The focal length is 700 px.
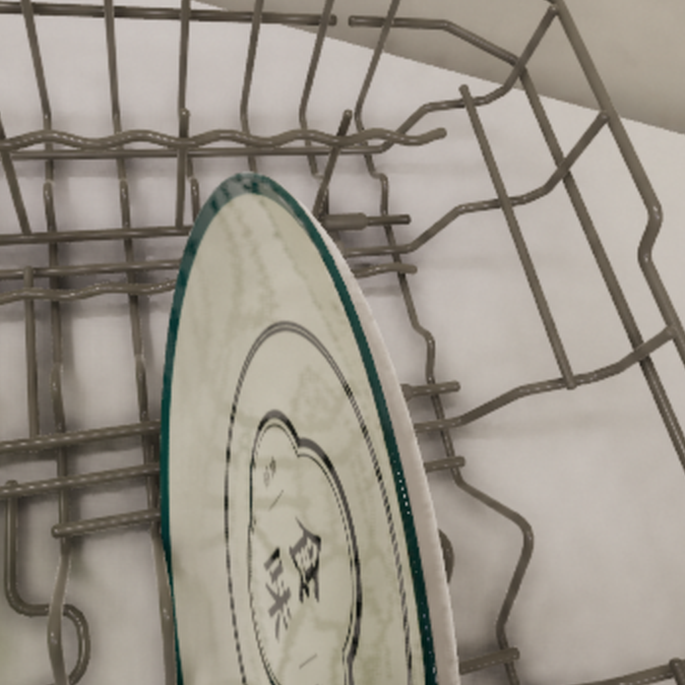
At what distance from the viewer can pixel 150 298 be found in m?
0.293

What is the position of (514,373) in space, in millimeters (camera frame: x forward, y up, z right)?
(321, -14, 79)

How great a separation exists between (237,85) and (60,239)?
0.436 feet

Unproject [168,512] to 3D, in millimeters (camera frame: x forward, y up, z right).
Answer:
(244, -58, -59)

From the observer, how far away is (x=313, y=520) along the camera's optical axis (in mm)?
153

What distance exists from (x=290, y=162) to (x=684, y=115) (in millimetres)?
265

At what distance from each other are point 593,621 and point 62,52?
0.349 m

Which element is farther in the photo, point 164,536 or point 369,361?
point 164,536

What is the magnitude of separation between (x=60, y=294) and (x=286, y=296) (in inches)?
5.64

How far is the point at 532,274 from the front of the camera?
0.921 ft

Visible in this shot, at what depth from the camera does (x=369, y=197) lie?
34.5 centimetres

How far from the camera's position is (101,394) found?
270 mm

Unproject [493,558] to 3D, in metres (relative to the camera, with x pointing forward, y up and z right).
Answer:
(0.280, -0.085, 0.060)

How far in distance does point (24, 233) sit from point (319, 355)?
0.587ft

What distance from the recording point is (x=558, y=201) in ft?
1.234

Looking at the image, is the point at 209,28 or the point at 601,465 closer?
the point at 601,465

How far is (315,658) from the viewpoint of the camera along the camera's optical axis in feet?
0.505

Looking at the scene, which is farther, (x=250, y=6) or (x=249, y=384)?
(x=250, y=6)

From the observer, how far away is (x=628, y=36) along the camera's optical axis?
38.5 centimetres

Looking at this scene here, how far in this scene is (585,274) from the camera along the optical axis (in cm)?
35.8

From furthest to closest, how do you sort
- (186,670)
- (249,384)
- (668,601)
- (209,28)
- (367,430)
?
(209,28) → (668,601) → (186,670) → (249,384) → (367,430)

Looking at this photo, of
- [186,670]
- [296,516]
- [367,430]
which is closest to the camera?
[367,430]

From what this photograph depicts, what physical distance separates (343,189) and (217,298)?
0.523ft
